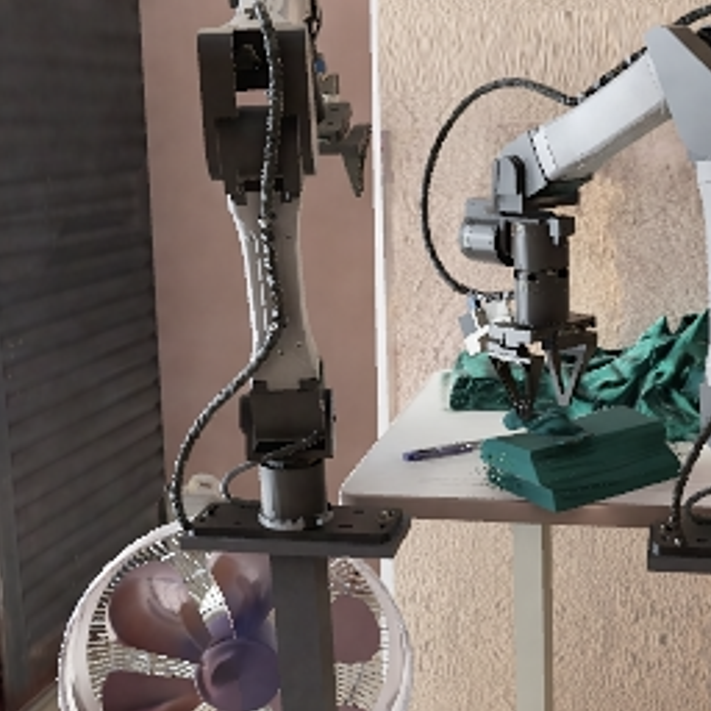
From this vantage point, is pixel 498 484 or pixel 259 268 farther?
pixel 498 484

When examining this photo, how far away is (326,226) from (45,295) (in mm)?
656

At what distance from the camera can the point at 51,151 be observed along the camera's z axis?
236.7 cm

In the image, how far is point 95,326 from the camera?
2.552 meters

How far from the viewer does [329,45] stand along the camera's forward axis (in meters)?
2.638

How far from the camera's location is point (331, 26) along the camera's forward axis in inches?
103.49

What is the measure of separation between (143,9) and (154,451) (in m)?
0.989

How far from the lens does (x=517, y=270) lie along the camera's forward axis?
1248 millimetres

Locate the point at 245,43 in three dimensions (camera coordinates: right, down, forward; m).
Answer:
(-0.092, -0.263, 1.039)

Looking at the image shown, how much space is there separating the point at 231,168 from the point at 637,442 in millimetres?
537

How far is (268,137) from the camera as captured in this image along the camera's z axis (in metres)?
1.004

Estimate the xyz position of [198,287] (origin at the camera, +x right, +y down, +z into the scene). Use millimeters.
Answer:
(-358, -155, 2818)

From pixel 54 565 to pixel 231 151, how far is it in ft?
5.198

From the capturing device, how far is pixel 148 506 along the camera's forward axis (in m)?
2.811

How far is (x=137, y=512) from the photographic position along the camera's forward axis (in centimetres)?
275.8

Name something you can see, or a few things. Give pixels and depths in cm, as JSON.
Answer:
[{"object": "folded green fabric", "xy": [517, 445], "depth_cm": 125.1}]

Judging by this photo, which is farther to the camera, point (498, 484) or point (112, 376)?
point (112, 376)
